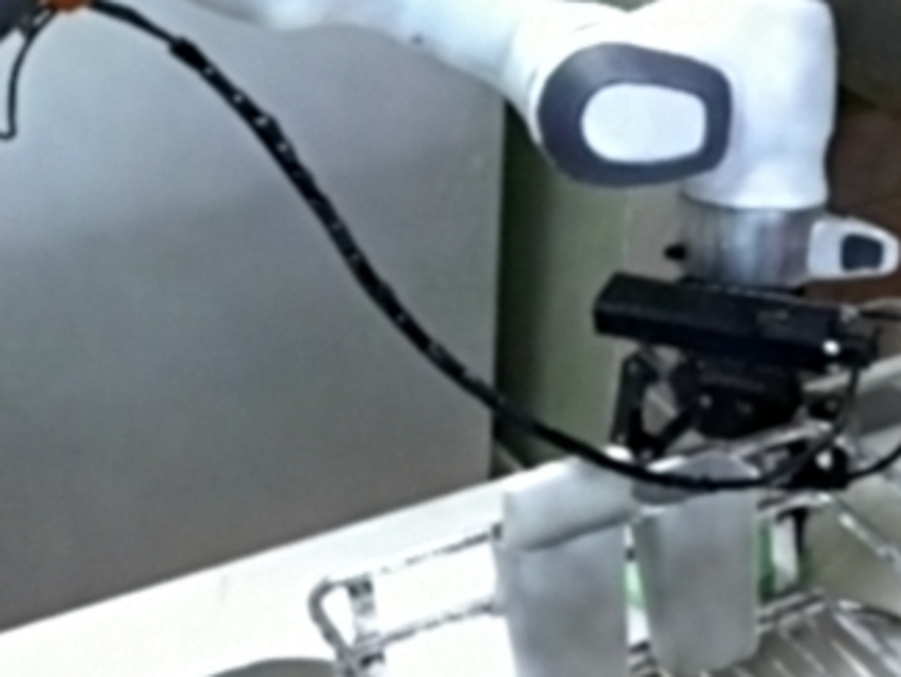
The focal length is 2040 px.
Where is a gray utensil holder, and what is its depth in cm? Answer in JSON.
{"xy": [589, 656], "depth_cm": 111.9}
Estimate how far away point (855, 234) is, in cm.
120.4
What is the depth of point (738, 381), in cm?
123.1
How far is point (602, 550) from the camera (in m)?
1.102
